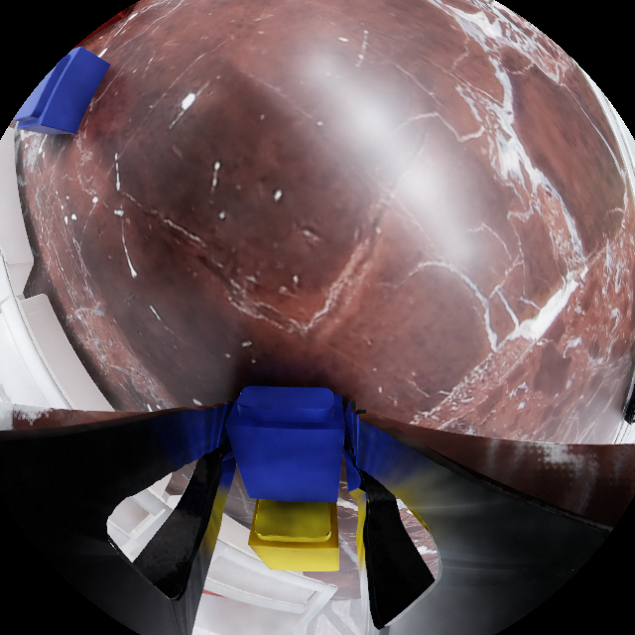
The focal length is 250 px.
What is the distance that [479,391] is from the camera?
0.076m

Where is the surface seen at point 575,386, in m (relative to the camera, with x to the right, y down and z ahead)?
(0.138, 0.037, 0.078)

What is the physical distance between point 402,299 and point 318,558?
0.098m

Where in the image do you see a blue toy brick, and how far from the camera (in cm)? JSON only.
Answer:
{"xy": [307, 444], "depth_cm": 6.1}

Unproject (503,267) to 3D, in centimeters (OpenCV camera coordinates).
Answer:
(5.8, -1.6, 6.2)

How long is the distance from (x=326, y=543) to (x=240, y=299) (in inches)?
3.36

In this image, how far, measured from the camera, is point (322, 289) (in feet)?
0.213

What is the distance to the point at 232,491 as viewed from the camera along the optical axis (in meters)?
0.095

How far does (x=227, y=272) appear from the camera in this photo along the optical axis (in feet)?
0.208

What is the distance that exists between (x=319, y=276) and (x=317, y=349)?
0.021 meters

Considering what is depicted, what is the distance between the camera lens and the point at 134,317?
0.068 meters

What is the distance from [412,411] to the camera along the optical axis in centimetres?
7.8

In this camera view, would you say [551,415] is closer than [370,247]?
No

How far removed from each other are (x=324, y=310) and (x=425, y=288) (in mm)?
28

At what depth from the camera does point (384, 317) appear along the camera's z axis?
0.220ft

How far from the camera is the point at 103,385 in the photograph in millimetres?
78

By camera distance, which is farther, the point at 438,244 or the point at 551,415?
the point at 551,415
